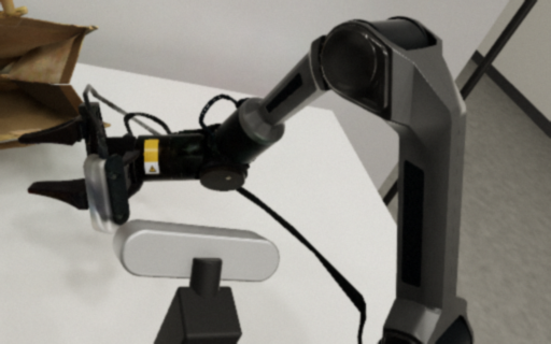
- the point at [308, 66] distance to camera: 46.7 cm
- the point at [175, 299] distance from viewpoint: 25.8 cm
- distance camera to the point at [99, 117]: 60.3 cm
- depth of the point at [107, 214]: 53.9 cm
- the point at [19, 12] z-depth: 62.7 cm
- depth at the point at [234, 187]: 61.8 cm
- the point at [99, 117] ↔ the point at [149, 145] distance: 7.3 cm
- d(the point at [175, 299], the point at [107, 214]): 31.0 cm
